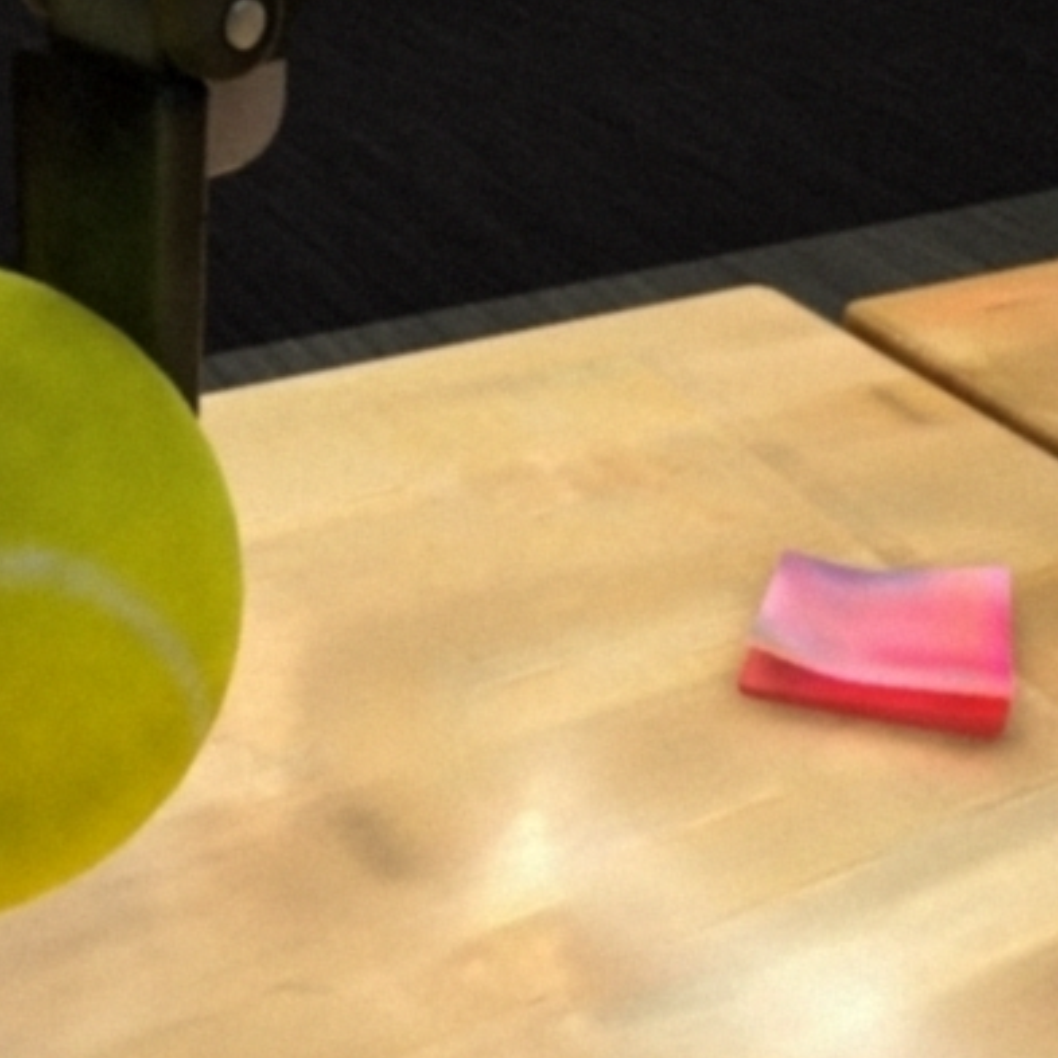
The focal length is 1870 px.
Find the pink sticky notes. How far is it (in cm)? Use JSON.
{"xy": [833, 615], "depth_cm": 47.7}
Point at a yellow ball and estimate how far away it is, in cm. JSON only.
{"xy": [30, 502], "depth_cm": 15.5}
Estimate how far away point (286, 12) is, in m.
0.180
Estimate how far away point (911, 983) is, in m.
0.376
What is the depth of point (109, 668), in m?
0.159
